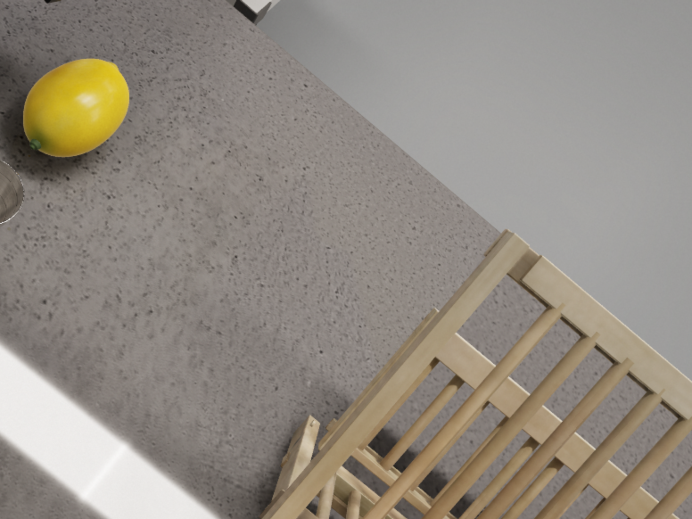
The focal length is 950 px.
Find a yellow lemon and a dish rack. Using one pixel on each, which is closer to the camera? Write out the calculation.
Yellow lemon: at (66, 112), depth ≈ 64.4 cm
Dish rack: at (690, 405), depth ≈ 48.4 cm
Comparison: 48.4 < 64.4
Closer to the camera: dish rack
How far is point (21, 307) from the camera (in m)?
0.632
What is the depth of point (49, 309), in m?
0.639
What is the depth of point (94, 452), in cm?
61.1
